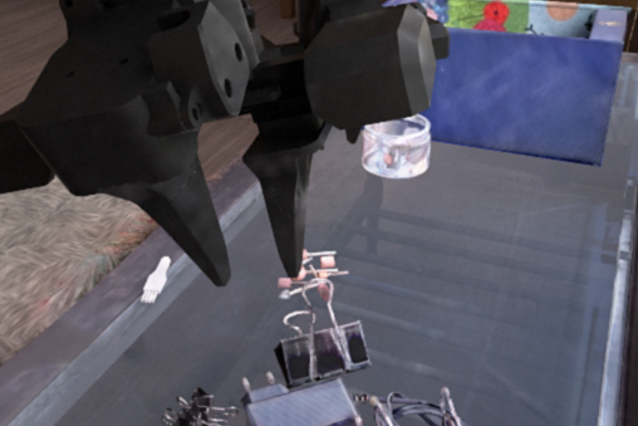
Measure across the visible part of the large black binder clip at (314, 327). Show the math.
Physical size ≈ 6.7 cm
Endpoints: (304, 285), (327, 378)
Apparent size = √((327 - 304)² + (378 - 285)²) = 96 px
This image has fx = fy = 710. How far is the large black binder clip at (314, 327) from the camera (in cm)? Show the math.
Distance = focal length · physical size / apparent size = 710 · 6.7 / 96 = 49.6 cm
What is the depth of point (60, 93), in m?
0.219
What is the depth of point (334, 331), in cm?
51.5
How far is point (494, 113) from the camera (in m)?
0.798
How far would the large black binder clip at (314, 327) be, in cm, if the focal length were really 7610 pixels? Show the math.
Distance = focal length · physical size / apparent size = 7610 · 6.7 / 96 = 531.1 cm
